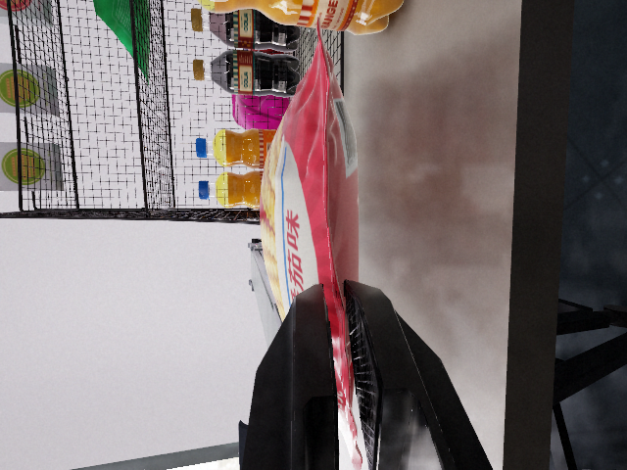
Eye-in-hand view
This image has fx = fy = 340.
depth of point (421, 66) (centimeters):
19.5
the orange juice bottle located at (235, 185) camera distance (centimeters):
51.3
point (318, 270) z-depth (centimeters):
11.1
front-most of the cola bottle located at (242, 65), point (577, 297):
cola bottle located at (242, 65)
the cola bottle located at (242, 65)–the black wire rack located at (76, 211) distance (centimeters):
34.1
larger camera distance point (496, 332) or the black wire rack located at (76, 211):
black wire rack located at (76, 211)
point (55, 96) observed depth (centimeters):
46.6
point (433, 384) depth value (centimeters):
6.3
